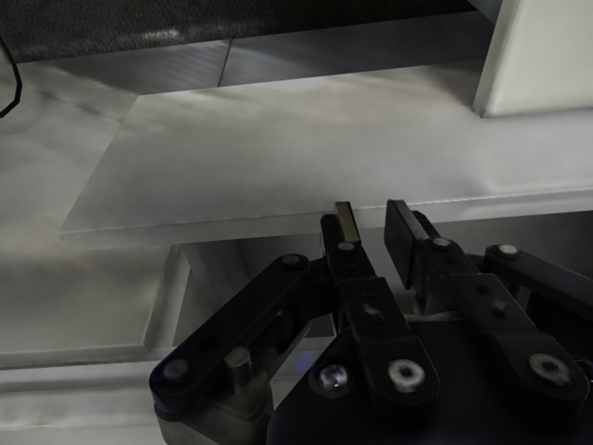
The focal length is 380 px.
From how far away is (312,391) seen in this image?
2.89 inches

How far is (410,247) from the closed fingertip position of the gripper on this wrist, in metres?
0.036

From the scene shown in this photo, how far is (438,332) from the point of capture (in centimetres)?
8.6

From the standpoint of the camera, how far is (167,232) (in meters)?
0.226

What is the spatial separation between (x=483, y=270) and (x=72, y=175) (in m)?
0.548

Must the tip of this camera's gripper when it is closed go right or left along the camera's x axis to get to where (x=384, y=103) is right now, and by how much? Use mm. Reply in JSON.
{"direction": "right", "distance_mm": 37}

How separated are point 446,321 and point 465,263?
1.09 inches

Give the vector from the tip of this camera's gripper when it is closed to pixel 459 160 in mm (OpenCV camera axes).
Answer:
(70, -39, 68)

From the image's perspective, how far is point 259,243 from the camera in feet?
1.411

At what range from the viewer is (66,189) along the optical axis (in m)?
0.495

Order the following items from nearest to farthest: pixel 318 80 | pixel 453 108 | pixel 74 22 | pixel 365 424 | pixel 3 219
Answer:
pixel 365 424, pixel 453 108, pixel 318 80, pixel 3 219, pixel 74 22

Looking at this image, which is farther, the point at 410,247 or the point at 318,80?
the point at 318,80

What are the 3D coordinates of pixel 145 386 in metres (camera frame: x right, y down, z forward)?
(-0.117, 0.127, 0.293)

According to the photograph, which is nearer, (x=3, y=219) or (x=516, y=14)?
(x=516, y=14)

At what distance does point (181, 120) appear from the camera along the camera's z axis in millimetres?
306

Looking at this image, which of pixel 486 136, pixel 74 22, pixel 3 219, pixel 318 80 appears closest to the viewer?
pixel 486 136

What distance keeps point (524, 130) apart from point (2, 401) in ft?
1.418

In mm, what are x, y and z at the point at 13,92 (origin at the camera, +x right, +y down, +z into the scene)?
(-557, -256, 742)

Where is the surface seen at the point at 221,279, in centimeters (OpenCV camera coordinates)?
(-8.0, 6.1, 40.5)

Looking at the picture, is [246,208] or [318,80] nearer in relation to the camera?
[246,208]

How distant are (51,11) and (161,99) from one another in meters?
0.812

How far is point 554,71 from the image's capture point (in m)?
0.242

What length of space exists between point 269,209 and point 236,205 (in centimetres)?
2.1

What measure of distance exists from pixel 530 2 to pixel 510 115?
7.3cm

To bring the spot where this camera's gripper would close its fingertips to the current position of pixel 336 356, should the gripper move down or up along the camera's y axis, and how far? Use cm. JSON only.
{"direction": "down", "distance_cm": 2.9}

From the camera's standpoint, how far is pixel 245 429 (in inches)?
2.99

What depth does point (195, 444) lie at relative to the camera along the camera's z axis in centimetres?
7.9
